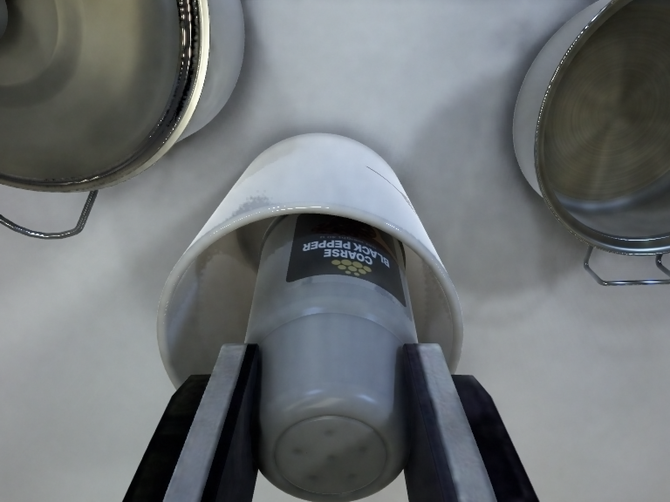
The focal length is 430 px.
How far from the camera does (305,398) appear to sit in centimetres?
6.7

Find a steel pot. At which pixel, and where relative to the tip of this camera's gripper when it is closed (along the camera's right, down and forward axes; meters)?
(202, 105), offset (-0.041, -0.072, 0.049)

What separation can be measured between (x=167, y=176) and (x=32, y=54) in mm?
92

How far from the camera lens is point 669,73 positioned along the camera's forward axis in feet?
0.577

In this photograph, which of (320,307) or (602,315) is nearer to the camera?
(320,307)

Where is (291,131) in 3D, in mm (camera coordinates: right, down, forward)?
(-19, -52, 186)

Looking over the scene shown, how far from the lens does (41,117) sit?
0.110 metres

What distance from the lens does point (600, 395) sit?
24.7cm

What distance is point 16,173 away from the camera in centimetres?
12.1

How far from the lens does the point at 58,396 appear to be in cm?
24.6

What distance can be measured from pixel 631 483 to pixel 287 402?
0.315 m

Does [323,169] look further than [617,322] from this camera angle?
No

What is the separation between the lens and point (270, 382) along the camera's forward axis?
73 millimetres

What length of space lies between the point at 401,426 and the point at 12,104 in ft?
0.391

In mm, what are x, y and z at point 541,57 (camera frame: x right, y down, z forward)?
(79, -74, 165)

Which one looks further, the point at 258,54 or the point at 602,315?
the point at 602,315

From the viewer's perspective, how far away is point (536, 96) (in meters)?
0.159

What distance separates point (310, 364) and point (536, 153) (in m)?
0.122
